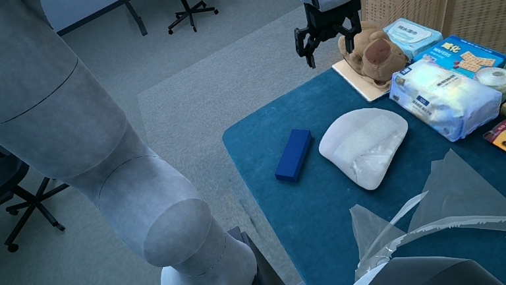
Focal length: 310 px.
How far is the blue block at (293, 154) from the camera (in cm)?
82.7
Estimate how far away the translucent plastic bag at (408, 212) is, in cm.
51.7
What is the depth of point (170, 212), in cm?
33.8
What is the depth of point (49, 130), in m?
0.277
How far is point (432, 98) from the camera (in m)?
0.711
